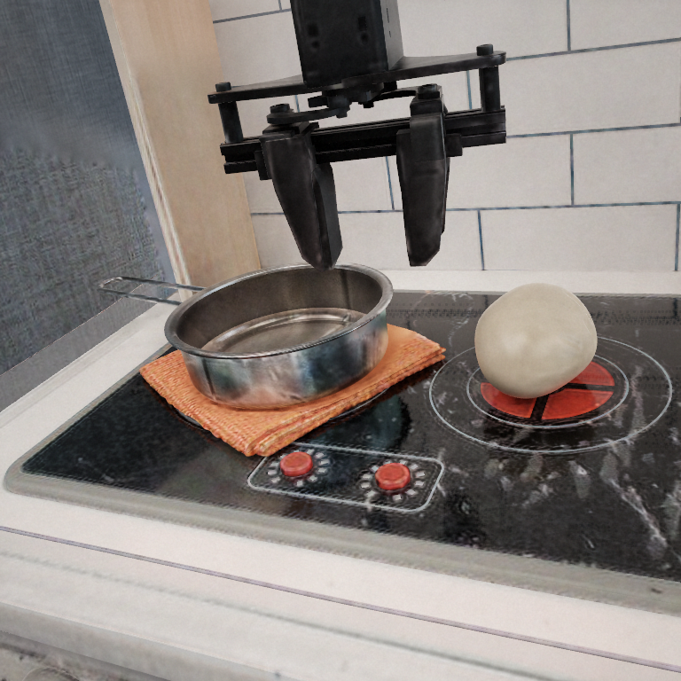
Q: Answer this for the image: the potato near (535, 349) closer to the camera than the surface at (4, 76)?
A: Yes
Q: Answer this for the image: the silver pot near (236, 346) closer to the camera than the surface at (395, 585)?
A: No
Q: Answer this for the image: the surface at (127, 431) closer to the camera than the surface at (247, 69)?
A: Yes
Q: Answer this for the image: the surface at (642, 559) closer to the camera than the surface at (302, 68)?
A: Yes
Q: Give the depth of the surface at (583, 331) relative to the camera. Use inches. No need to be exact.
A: 11 inches
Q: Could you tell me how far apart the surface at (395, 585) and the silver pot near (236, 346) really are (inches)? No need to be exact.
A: 7 inches
